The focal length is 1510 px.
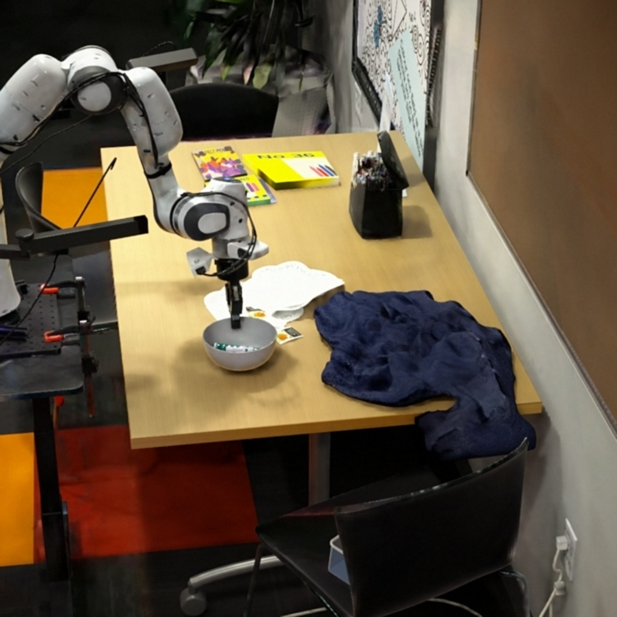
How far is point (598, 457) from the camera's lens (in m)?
3.113

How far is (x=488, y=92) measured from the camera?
3.700 metres

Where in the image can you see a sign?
(385, 120)

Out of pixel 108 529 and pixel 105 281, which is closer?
pixel 108 529

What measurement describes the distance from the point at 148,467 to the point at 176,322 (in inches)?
33.93

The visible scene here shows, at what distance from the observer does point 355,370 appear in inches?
135.31

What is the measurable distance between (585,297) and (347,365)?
60.9 centimetres

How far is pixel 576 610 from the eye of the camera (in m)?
3.342

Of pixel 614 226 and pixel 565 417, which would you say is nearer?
pixel 614 226

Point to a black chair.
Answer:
(417, 514)

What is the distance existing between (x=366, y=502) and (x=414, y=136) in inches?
58.02

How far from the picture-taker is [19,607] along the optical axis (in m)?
3.854

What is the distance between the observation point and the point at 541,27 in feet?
10.619

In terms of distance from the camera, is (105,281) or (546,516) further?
(105,281)

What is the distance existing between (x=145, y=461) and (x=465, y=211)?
1187 mm

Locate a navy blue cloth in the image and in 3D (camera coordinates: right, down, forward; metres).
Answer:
[437, 361], at (0.287, 0.118, 3.352)

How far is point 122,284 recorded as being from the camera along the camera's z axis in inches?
149.59

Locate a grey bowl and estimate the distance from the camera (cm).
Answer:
(221, 329), 350.7 cm

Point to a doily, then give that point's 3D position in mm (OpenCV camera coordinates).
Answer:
(319, 283), at (27, -63, 3797)

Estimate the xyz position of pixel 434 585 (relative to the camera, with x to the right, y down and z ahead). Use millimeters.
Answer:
(263, 581, 3163)

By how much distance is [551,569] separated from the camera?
3.510 m

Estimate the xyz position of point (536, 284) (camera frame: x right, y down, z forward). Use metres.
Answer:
(0.515, -0.055, 3.414)
